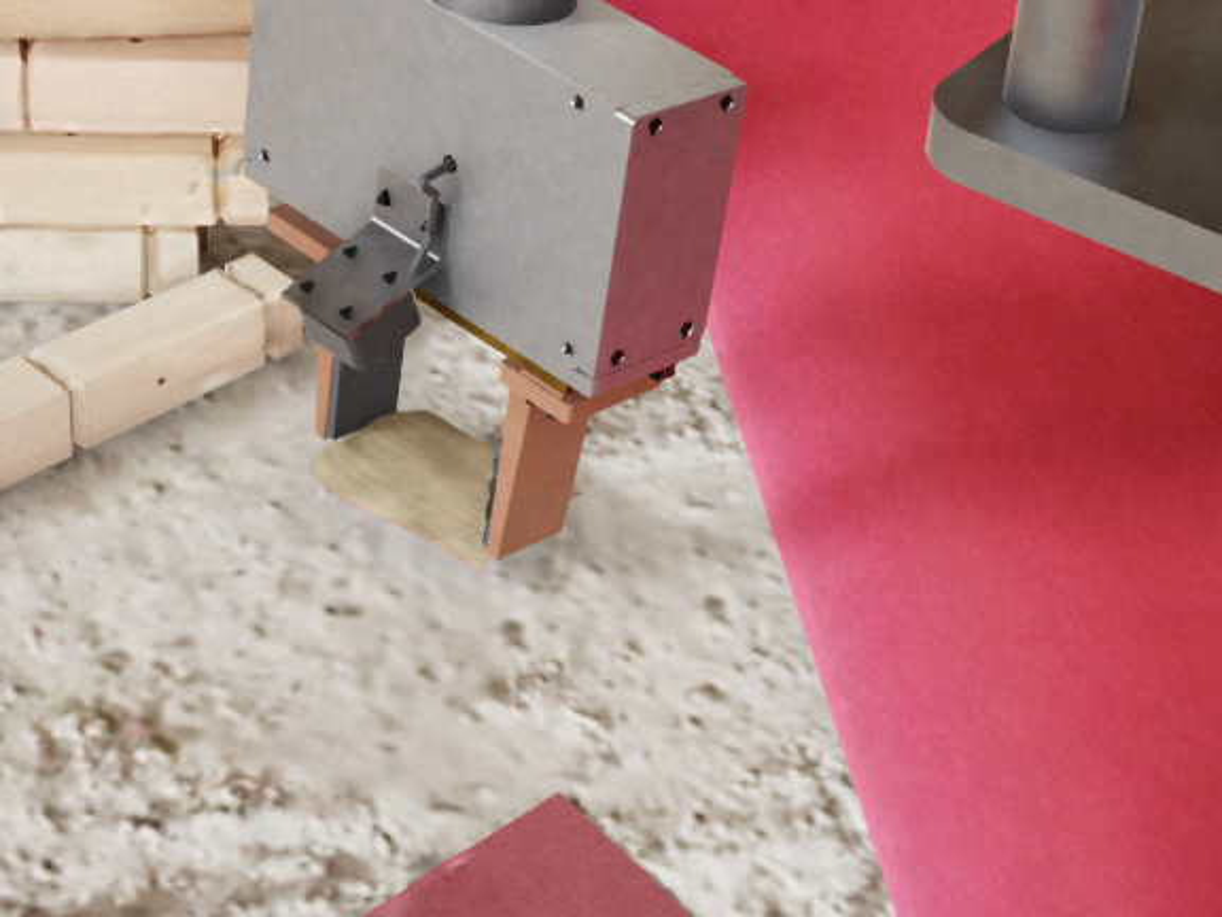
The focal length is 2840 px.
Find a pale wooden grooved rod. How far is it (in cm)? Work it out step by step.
Position in the image: (111, 374)
Opposite edges: (114, 314), (160, 413)
Span in the image = √((160 - 114)² + (413 - 314)²) = 109 px
Physical span ≈ 3.4 cm
Distance = focal length × physical span / span in the image = 2840 × 3.4 / 109 = 88.6 cm
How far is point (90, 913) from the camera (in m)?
0.71
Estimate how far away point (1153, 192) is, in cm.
45.1
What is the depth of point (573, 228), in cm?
73.3
